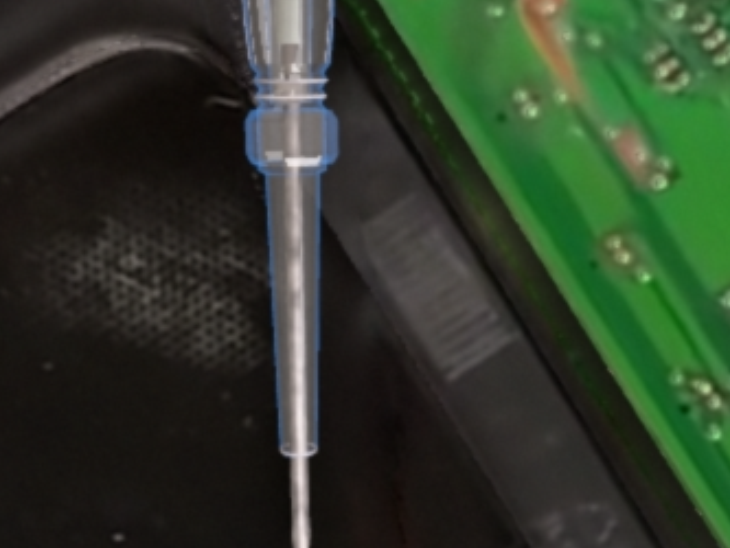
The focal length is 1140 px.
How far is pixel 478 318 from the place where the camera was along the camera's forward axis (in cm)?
19.1

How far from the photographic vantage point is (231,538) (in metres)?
0.196

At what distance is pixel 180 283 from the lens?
7.66 inches

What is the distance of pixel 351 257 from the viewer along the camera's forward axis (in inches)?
7.53

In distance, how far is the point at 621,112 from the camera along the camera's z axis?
181mm

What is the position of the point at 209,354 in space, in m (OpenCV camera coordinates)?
(-0.027, 0.014, 0.195)

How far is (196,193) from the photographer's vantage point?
0.194 meters

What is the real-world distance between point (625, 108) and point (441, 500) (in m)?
0.072

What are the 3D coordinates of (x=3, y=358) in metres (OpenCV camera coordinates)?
(-0.062, 0.015, 0.196)

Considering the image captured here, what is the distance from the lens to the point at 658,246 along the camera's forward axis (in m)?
0.181

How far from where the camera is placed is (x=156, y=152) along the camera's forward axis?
0.194m

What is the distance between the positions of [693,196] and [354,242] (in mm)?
55

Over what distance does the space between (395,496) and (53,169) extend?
0.081 meters

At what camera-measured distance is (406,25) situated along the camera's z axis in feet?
0.593

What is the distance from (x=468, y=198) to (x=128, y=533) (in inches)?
3.24

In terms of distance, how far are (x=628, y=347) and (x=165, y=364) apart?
77 mm

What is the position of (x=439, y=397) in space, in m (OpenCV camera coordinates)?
(0.013, 0.021, 0.192)

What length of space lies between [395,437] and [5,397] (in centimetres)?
6.8
